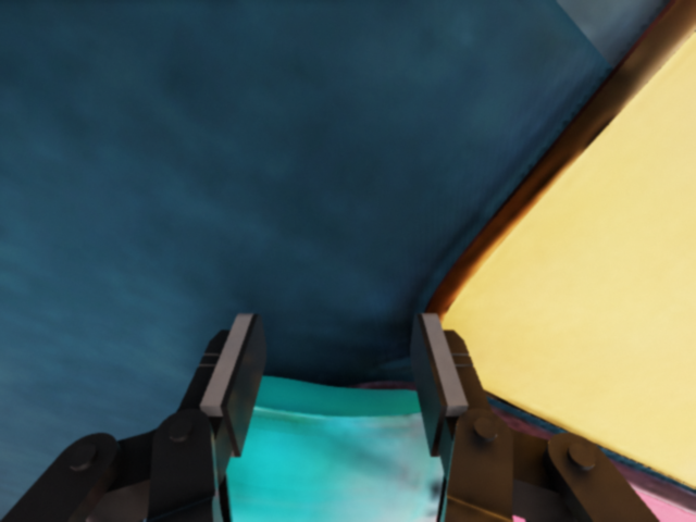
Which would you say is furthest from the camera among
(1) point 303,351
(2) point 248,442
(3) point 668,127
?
(1) point 303,351

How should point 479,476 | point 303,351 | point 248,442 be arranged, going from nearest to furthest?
1. point 479,476
2. point 248,442
3. point 303,351

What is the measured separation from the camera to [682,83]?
94mm

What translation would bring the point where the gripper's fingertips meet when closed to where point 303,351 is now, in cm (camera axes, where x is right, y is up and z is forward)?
(-1.5, -1.0, 2.6)

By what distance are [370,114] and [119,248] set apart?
0.09 m

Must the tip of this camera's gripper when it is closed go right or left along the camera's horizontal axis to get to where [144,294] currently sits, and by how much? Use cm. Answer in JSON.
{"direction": "left", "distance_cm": 7.1}

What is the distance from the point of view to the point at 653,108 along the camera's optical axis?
3.81 inches

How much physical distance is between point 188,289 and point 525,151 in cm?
12.0

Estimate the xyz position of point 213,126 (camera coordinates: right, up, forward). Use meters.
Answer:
(-0.038, 0.038, 0.103)

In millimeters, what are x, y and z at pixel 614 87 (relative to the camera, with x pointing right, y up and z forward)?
(68, 44, 94)

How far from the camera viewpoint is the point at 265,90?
0.10m

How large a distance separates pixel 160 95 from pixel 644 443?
246 mm

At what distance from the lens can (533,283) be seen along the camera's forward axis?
127 millimetres

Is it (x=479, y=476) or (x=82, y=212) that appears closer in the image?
(x=479, y=476)

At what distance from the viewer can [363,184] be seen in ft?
0.37

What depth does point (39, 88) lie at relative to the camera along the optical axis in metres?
0.10

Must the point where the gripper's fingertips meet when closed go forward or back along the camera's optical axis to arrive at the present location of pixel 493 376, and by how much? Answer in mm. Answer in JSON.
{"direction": "forward", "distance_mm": 29}

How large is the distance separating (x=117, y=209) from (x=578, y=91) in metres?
0.14

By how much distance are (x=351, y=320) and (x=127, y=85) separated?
0.10 metres

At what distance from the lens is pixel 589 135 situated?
100 mm

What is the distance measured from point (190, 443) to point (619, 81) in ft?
0.44

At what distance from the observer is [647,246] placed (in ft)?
0.39

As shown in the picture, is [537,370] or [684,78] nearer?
[684,78]

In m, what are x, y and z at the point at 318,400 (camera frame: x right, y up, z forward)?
(-0.011, -0.053, 0.139)

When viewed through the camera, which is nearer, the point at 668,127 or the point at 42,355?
the point at 668,127

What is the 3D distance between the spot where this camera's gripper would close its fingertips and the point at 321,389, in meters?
0.04

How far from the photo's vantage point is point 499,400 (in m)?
0.16
